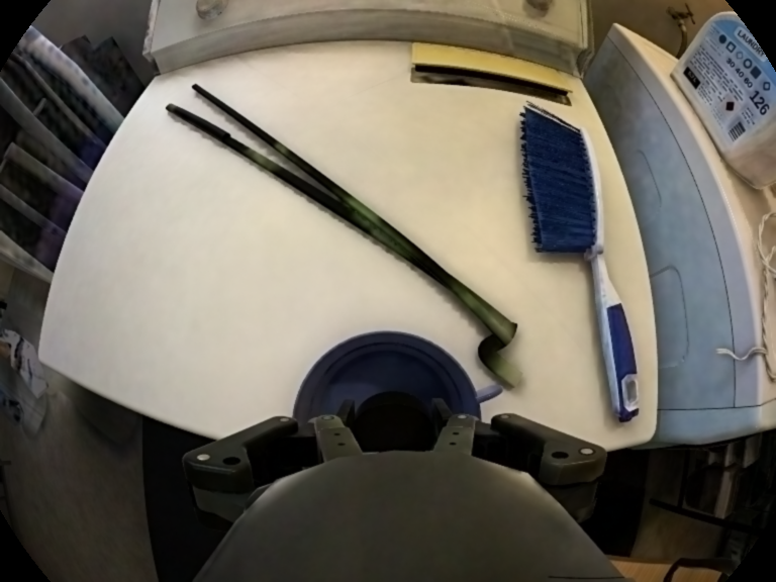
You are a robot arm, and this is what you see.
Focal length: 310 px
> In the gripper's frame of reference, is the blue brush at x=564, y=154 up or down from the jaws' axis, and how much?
8.2 inches up
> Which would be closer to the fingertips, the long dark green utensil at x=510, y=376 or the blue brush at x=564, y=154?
the long dark green utensil
